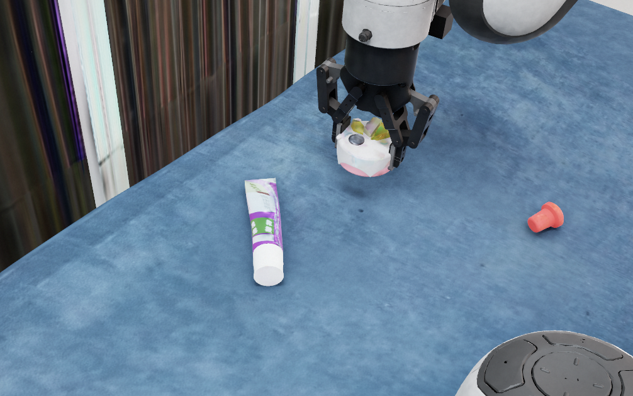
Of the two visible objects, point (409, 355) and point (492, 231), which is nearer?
point (409, 355)

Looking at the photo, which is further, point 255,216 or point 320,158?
point 320,158

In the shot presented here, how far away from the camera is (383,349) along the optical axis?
2.465 ft

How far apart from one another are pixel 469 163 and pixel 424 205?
10.7 centimetres

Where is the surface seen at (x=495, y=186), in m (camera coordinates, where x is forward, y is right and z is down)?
(0.945, 0.222, -0.014)

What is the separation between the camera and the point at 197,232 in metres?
0.849

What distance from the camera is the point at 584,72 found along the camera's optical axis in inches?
45.43

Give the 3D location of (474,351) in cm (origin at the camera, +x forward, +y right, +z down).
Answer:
(75.8, 15.7, 15.3)

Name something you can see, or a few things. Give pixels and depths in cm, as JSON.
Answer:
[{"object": "tube", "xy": [263, 230], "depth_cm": 81.5}, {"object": "small stopper shaped toy", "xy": [540, 220], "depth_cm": 87.6}]

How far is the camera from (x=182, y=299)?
777 millimetres

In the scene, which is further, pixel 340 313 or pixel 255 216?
pixel 255 216

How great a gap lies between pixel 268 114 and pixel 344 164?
200 mm

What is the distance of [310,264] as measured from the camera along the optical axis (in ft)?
2.711

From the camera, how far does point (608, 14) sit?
1292 mm

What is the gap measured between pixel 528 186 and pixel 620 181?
0.122m

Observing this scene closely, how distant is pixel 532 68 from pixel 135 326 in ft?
2.370

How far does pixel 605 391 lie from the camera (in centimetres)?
31.1

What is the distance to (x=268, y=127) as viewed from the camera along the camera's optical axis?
100.0cm
